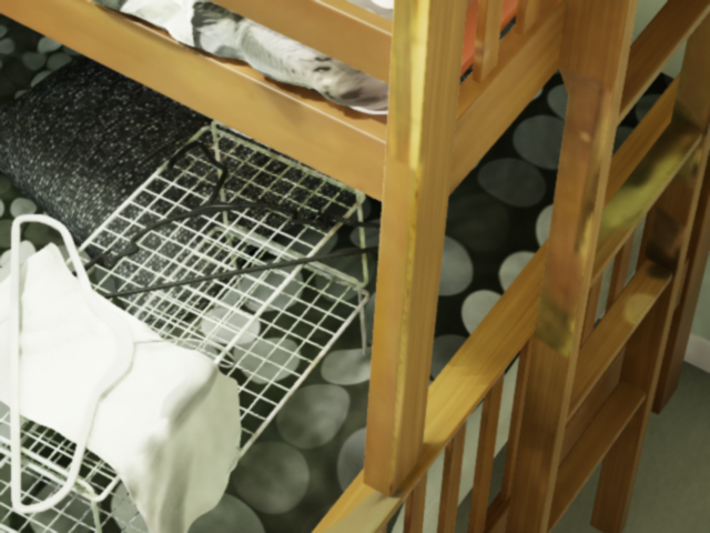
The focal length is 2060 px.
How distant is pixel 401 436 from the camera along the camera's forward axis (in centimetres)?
244.4

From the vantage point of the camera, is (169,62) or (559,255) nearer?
(169,62)

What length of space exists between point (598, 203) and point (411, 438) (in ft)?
1.188

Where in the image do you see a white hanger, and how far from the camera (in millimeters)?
[114, 321], 2387 millimeters

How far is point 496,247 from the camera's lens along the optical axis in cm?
295.0

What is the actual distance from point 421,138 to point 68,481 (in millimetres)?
556

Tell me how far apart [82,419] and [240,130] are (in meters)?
0.371

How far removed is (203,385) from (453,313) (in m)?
0.605

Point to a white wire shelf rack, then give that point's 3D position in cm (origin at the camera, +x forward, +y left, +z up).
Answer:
[301, 380], at (259.2, 6.8, -14.3)

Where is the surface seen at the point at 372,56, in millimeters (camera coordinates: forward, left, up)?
(2033, -17, 208)

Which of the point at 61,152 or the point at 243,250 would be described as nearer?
the point at 243,250

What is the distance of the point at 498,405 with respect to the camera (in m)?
2.825

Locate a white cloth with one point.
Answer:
[180, 436]

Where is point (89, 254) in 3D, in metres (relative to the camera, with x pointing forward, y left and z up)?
(2.908, 0.375, 0.016)

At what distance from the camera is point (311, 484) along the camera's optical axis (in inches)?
105.84

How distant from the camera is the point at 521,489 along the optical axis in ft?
9.705

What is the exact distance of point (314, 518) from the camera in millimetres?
2680

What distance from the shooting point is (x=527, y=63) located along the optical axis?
225.9cm

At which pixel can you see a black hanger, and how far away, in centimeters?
[212,208], 253.3 centimeters

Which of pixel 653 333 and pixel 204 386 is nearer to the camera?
pixel 204 386

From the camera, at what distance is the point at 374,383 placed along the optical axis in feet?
7.797
